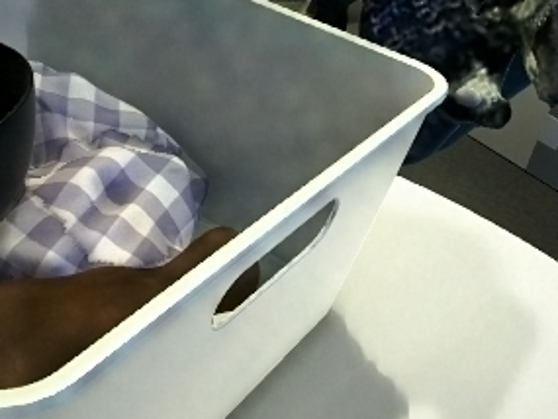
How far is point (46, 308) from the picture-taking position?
1.051 ft

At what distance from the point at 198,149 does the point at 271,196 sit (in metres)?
0.059

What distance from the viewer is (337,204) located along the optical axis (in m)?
0.348

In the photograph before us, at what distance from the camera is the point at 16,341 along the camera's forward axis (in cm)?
31.5

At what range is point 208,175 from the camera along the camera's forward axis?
0.511 meters

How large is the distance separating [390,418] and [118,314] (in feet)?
0.585

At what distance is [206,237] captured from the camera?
346 millimetres

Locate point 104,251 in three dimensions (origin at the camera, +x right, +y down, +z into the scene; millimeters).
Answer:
(-83, 20, 372)

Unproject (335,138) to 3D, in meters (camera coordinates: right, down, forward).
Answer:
(0.033, -0.041, 0.448)

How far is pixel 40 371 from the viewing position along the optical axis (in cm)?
31.6

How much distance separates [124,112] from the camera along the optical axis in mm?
471

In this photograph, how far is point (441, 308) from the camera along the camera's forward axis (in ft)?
1.649

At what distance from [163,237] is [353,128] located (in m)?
0.124

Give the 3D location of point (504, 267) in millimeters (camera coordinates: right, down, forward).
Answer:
(160, 41, 550)

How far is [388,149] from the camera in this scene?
36.9 cm
